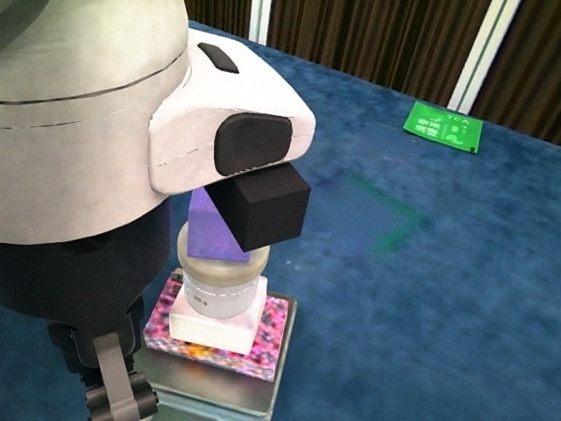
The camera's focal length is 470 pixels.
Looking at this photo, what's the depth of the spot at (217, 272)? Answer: Approximately 0.261m.
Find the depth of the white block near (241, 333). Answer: About 0.295m.
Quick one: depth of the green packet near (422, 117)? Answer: Looks like 0.660m.
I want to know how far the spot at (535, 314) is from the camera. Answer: Depth: 0.424m.
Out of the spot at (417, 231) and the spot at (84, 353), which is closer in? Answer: I'd say the spot at (84, 353).
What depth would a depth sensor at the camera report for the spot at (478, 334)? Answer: The spot at (478, 334) sits about 0.399m away.
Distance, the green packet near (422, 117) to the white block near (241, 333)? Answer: roughly 0.476m
